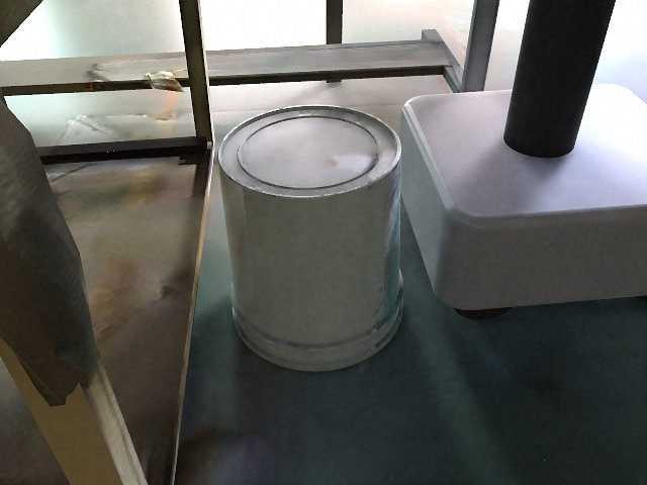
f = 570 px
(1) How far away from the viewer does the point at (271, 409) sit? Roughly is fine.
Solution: About 95 centimeters
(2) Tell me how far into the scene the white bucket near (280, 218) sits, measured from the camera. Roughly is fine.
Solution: About 82 centimeters
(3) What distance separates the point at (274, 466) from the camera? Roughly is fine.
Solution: About 87 centimeters
